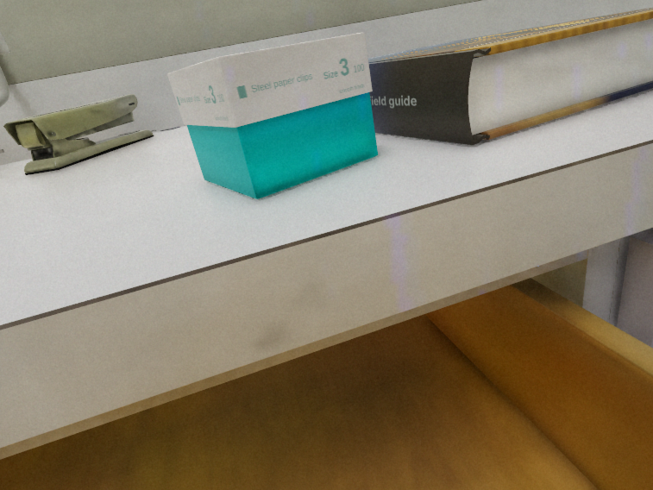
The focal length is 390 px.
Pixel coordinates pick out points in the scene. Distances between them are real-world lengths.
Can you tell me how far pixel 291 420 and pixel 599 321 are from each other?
18.6 cm

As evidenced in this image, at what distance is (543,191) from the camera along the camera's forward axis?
141 mm

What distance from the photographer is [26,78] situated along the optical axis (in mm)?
571

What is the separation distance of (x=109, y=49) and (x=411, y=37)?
48.2 cm

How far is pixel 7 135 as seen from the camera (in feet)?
1.874

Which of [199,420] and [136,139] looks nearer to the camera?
[199,420]

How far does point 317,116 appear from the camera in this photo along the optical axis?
175mm

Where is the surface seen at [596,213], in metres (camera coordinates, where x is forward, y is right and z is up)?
(0.152, 0.104, 0.012)

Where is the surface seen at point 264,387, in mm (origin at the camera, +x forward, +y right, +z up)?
(291, -46, -105)

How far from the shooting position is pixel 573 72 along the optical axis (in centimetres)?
20.2

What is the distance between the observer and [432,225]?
13.3 centimetres

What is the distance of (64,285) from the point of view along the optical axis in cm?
12.3

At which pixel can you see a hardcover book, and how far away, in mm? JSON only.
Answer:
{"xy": [471, 91], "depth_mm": 180}

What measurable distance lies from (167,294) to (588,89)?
231 millimetres

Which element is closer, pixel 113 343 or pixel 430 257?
pixel 113 343

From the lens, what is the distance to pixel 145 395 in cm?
12.5

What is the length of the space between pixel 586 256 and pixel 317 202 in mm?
134

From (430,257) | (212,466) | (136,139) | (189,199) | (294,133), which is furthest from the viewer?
(136,139)
